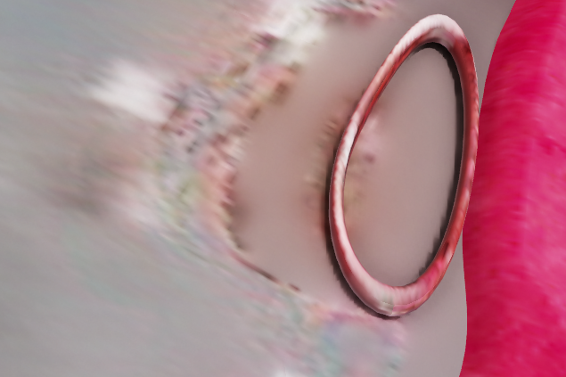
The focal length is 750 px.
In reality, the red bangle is 1.5in wide.
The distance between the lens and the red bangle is 7.8in.
